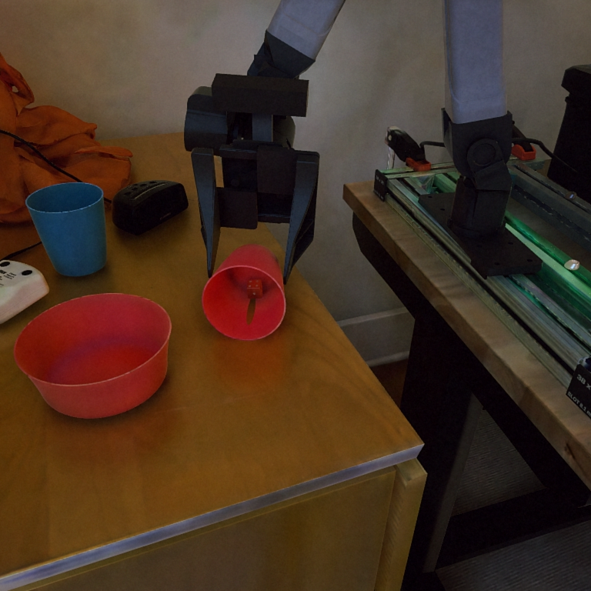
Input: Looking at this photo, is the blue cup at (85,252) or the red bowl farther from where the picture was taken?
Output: blue cup
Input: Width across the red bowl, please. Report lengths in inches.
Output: 4.6
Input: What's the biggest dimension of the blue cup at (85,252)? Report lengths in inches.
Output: 4.1
